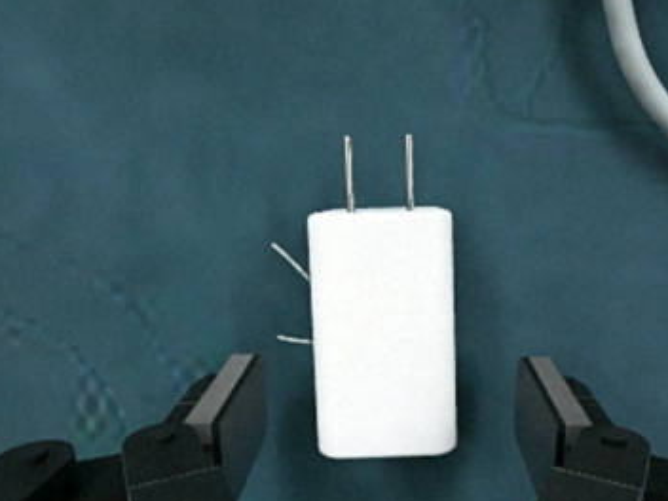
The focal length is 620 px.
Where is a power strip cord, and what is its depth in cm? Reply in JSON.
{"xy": [615, 4], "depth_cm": 15.0}
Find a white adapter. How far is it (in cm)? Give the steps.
Pixel: (401, 321)
Opposite edges: (311, 298), (453, 293)
Apparent size = √((453 − 311)² + (298 − 293)²) = 142 px
Actual size ≈ 2.9 cm
Distance from the camera = focal length × actual size / apparent size = 620 × 2.9 / 142 = 12.7 cm
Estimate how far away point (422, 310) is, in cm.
12.5
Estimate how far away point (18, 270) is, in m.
0.171
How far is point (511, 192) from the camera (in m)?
0.172
